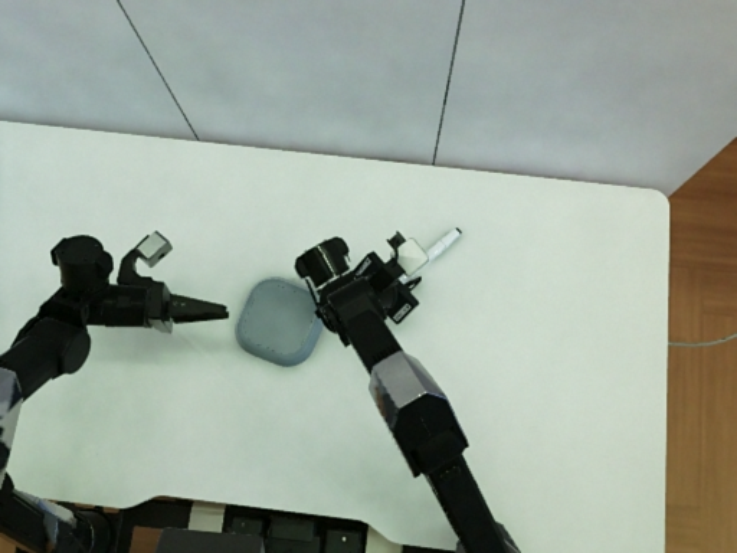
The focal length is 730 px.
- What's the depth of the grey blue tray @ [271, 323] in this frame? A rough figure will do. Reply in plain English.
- Maybe 45 inches.
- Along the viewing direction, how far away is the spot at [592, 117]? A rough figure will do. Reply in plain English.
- Maybe 40 inches.
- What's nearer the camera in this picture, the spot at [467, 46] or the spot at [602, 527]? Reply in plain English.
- the spot at [467, 46]
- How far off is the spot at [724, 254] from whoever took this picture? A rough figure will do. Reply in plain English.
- About 74 inches.
